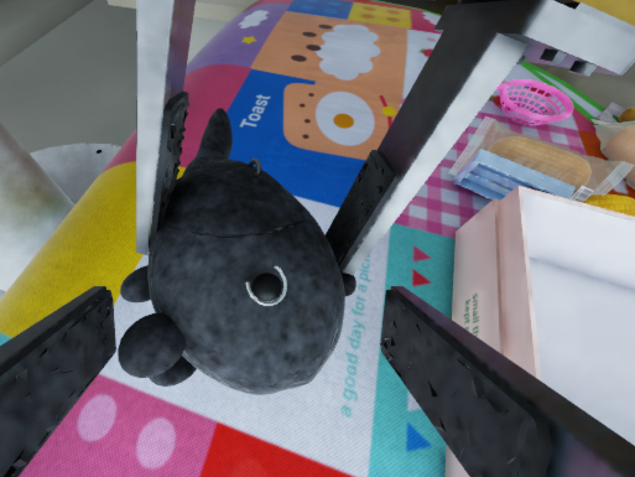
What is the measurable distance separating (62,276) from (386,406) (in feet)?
0.86

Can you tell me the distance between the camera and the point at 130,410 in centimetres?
16.9

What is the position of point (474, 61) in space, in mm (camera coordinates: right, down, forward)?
(34, -42, 76)

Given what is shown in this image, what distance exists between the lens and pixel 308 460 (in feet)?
0.60

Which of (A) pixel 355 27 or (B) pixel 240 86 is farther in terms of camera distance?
(A) pixel 355 27

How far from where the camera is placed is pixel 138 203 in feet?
0.26

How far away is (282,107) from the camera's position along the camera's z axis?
339mm

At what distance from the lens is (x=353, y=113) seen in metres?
0.35

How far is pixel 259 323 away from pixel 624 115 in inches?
20.05

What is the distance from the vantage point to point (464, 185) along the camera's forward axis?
0.32 m

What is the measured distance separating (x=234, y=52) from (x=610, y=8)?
0.42m

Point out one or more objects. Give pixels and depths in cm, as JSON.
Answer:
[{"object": "dark grey plush toy", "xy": [253, 260], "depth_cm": 8.0}, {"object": "pink toy scoop net", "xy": [510, 103], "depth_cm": 36.4}]

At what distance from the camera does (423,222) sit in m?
0.29

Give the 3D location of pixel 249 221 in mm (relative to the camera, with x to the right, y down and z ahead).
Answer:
(-22, -6, 85)

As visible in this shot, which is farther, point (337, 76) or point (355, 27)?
point (355, 27)

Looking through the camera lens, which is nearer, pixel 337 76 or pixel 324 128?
pixel 324 128

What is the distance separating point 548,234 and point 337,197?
157 millimetres

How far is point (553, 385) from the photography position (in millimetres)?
238
